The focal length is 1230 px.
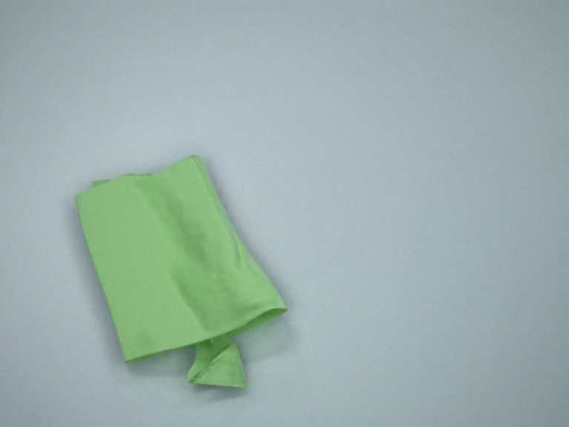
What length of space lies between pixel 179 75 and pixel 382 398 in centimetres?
20.6

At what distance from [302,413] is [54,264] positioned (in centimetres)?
14.1

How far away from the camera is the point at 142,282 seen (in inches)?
22.99

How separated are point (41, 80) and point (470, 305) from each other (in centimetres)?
25.2

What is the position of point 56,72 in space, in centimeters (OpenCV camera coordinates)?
(-12.1, -7.5, 65.5)

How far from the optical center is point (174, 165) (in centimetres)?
61.2

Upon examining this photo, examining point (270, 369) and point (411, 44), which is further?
point (411, 44)

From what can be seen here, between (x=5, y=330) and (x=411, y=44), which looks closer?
(x=5, y=330)

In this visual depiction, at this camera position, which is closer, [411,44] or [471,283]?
[471,283]

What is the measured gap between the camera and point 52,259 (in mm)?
603

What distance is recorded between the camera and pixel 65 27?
669 millimetres

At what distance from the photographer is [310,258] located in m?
0.610

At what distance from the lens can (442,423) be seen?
573 mm

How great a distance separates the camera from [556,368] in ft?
1.933

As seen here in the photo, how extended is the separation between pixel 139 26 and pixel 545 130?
22.5 centimetres

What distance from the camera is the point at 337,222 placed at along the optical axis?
0.621m

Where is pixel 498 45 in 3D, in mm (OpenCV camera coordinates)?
(117, -92, 678)
